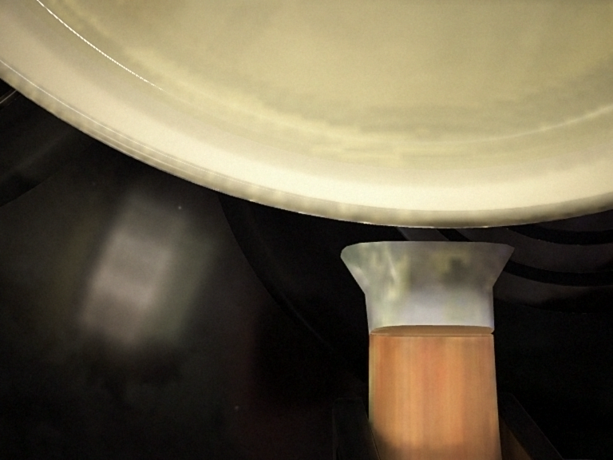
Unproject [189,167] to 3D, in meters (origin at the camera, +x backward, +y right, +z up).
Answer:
(-0.137, -0.022, 0.012)

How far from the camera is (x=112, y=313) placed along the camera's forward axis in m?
0.20

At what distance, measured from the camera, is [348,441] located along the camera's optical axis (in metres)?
0.14

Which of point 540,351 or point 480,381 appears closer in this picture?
point 480,381

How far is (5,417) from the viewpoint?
0.20 meters

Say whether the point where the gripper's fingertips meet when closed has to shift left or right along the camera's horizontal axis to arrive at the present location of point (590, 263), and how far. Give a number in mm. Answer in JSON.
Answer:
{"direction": "right", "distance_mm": 49}

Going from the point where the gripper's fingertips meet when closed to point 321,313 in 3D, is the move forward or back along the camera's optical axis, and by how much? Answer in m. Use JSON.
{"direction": "forward", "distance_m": 0.036}

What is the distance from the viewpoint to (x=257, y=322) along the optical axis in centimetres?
20.5

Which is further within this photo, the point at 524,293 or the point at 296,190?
the point at 524,293

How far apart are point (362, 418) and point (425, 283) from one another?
3.1cm

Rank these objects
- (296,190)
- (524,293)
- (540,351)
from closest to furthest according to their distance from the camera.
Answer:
1. (296,190)
2. (524,293)
3. (540,351)

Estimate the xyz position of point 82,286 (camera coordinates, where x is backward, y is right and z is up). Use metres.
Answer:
(-0.205, -0.063, -0.016)

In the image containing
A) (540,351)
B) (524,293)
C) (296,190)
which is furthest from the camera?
(540,351)

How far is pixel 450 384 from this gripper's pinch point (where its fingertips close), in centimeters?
2.8

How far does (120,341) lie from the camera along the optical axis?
0.671ft

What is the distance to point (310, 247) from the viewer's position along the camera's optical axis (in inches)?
8.23

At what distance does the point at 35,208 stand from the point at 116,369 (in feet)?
0.17

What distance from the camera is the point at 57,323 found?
0.20 m

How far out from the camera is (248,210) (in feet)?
0.66

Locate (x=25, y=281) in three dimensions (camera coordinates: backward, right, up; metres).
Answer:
(-0.205, -0.079, -0.014)

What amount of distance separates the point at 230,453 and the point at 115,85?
10.4 cm

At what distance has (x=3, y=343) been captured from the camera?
20.4 centimetres

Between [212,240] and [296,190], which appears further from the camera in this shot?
[212,240]

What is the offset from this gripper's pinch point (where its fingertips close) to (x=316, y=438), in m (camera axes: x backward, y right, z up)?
(-0.039, -0.023, -0.011)

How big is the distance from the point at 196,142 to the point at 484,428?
0.08m

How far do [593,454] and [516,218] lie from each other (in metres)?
0.10

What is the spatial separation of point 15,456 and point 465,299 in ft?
0.45
